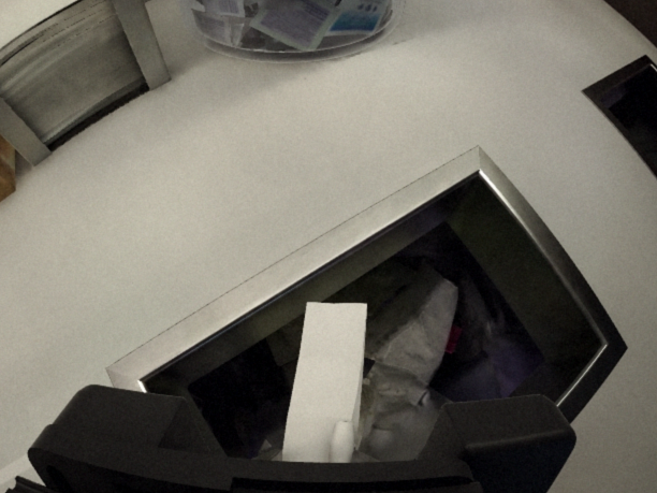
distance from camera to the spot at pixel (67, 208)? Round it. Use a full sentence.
The spot at pixel (67, 208) is at a depth of 22 centimeters.
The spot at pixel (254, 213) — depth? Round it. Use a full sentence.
The camera sees the spot at pixel (254, 213) at a depth of 22 centimeters.
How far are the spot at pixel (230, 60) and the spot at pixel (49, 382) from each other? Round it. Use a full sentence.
As the crow flies, the spot at pixel (230, 60) to the spot at pixel (49, 382) is 27 centimeters.
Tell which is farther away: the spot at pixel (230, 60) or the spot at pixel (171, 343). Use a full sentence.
Ranking the spot at pixel (230, 60) and the spot at pixel (171, 343) by depth, the farther comes out as the spot at pixel (230, 60).
